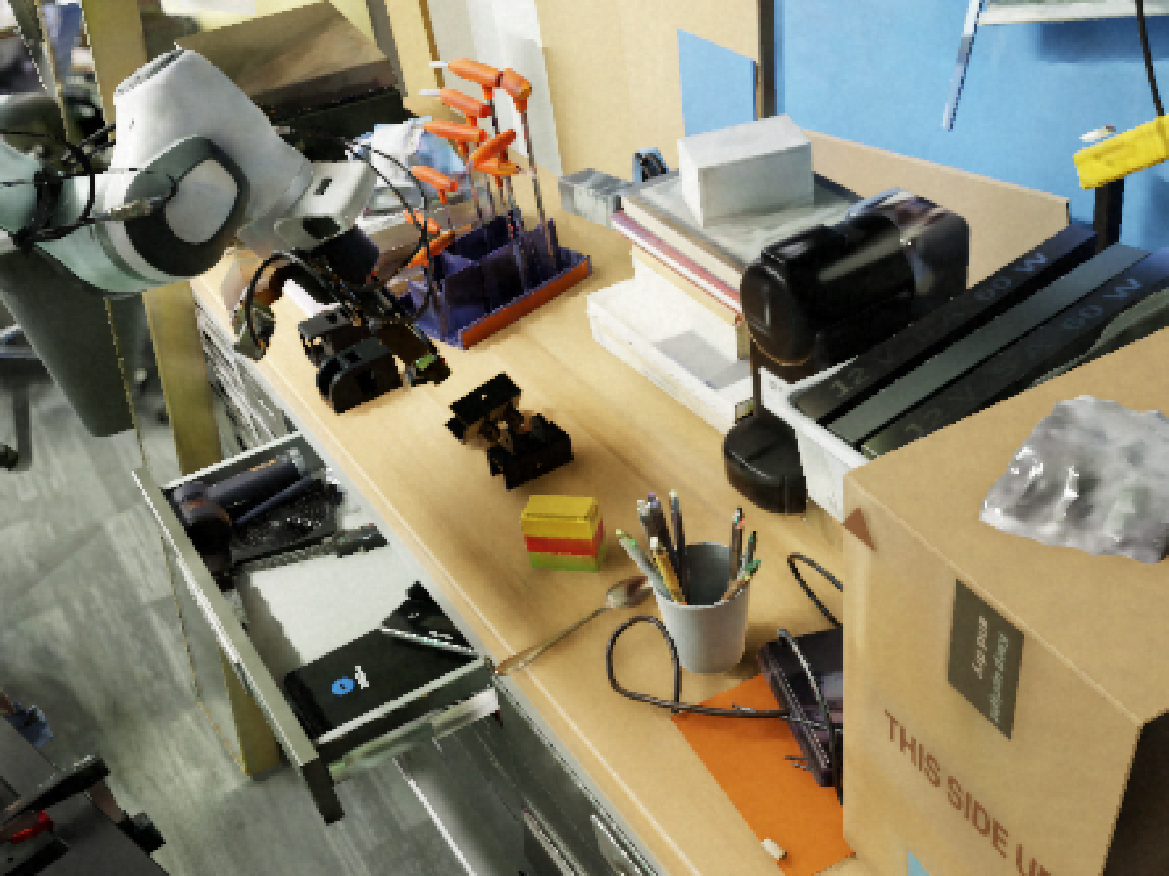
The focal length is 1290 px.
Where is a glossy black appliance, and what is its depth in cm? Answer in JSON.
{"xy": [799, 332], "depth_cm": 106.0}
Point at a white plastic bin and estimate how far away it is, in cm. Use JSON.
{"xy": [817, 440], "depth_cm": 101.2}
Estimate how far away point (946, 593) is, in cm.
64.2
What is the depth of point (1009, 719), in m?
0.629
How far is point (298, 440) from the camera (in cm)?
155.0
